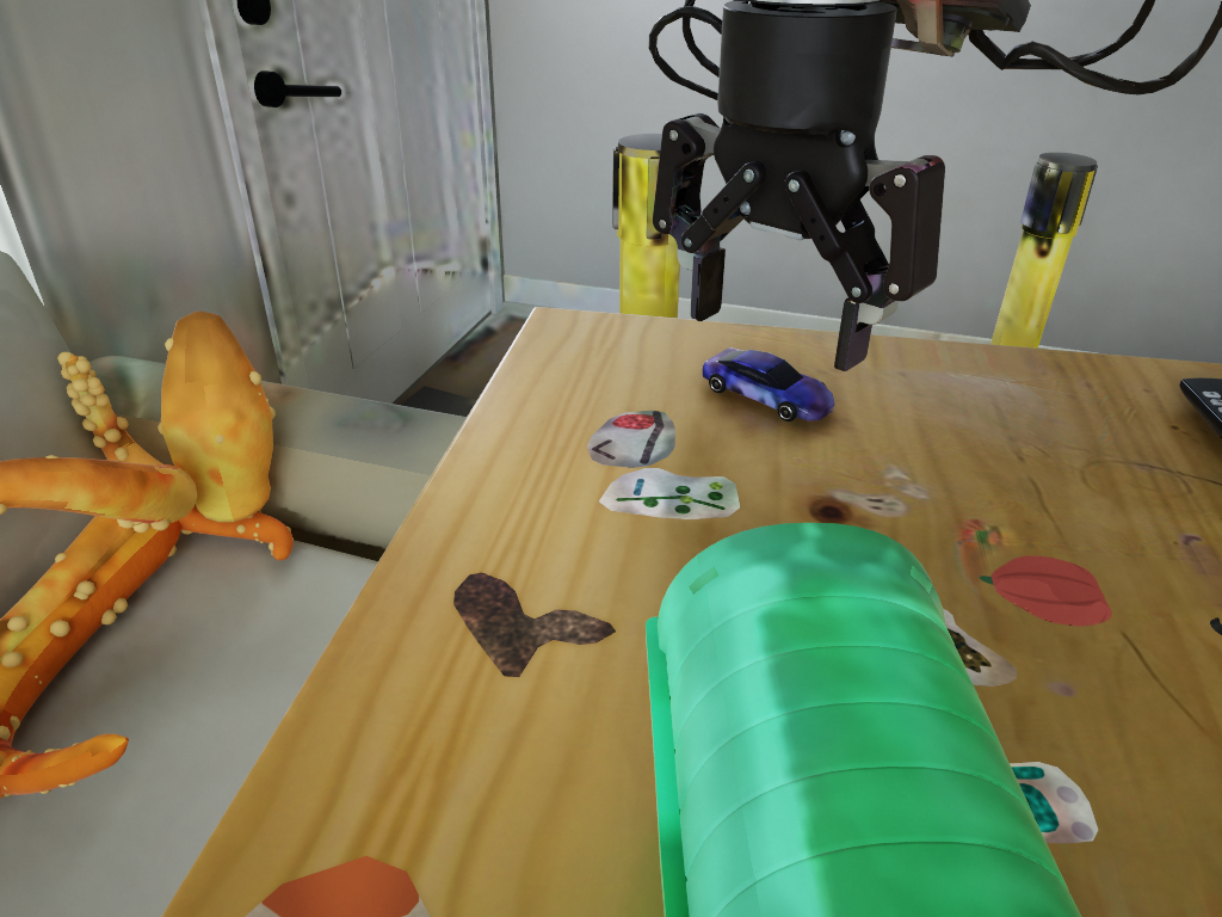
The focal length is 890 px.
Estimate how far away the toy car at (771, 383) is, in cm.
50.2
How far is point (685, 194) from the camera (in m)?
0.489
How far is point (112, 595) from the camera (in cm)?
110.6
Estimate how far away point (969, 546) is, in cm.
38.6
